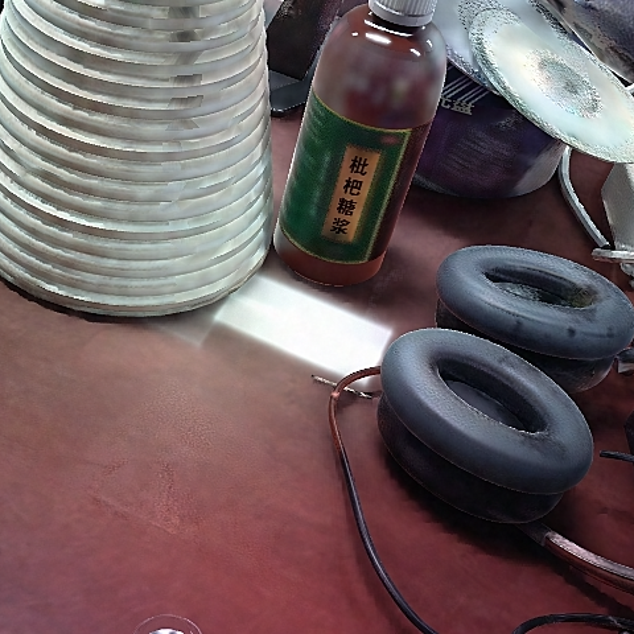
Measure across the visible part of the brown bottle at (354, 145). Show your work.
Actual size ~ 5.9 cm
Edge pixels: (300, 130), (417, 163)
Apparent size = sqrt((417 - 300)**2 + (163 - 130)**2) = 122 px
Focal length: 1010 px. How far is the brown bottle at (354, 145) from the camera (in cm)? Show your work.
Distance from the camera = focal length * actual size / apparent size = 1010 * 5.9 / 122 = 48.8 cm
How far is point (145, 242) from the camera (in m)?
0.464
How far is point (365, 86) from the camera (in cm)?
45.0
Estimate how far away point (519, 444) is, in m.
0.402
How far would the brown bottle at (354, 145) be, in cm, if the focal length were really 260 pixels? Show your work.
Distance from the camera = focal length * actual size / apparent size = 260 * 5.9 / 122 = 12.6 cm
